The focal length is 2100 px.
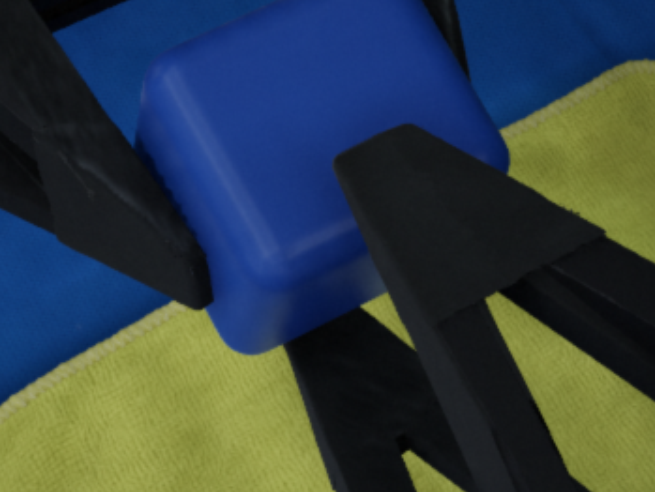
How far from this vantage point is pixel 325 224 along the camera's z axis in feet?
1.01

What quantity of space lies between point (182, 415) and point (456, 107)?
314 millimetres

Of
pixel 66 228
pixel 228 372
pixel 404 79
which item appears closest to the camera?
pixel 404 79

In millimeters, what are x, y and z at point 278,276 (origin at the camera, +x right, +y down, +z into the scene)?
(-7, 5, 308)

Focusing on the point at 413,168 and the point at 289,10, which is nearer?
the point at 413,168

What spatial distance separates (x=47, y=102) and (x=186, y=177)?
0.099ft

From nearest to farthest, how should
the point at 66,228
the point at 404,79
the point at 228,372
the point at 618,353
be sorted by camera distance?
the point at 618,353 → the point at 404,79 → the point at 66,228 → the point at 228,372

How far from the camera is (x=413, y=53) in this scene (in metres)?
0.32

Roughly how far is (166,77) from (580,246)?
7.3 centimetres

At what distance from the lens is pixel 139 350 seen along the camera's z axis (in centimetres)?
62.3

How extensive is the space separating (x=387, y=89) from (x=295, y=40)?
0.02 m

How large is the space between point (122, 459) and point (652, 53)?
0.22 metres

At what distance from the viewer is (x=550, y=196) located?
656 millimetres

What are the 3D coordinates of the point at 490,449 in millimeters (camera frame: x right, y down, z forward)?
(20, 25, 263)

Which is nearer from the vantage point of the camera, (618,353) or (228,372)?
(618,353)

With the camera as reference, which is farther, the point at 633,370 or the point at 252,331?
the point at 252,331

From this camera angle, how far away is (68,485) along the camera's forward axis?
60.6cm

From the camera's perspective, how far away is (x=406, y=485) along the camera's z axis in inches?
13.79

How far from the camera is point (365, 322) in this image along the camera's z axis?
0.36m

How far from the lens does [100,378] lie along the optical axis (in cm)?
61.8

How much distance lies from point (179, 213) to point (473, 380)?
0.268 feet

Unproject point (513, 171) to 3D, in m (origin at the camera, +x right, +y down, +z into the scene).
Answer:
(0.058, -0.023, 0.659)

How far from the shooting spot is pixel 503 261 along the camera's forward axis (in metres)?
0.27
